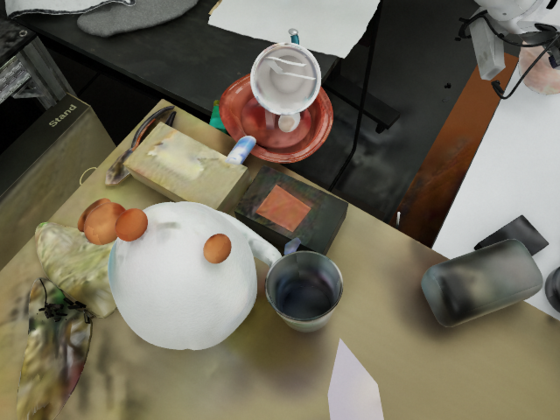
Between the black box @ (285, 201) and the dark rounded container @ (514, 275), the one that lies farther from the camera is the black box.
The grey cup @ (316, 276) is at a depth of 605 mm.
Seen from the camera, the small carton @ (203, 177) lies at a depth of 676 mm.
